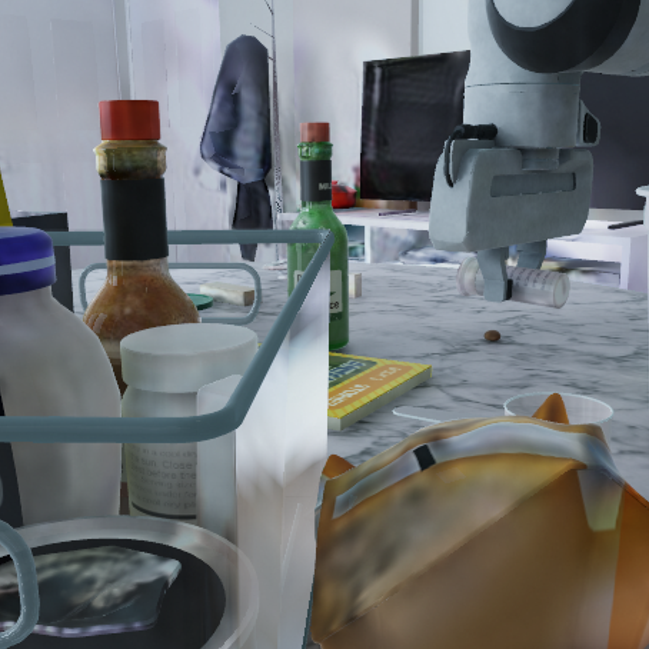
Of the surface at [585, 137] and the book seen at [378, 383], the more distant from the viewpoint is the surface at [585, 137].
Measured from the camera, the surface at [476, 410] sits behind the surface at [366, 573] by 11.1 inches.
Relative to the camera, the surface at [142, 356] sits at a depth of 10.7 inches.
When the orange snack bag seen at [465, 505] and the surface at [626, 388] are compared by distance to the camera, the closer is the orange snack bag seen at [465, 505].
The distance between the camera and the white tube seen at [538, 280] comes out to 26.4 inches.
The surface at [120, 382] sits 12.7 inches from the camera.
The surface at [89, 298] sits 36.5 inches from the camera.
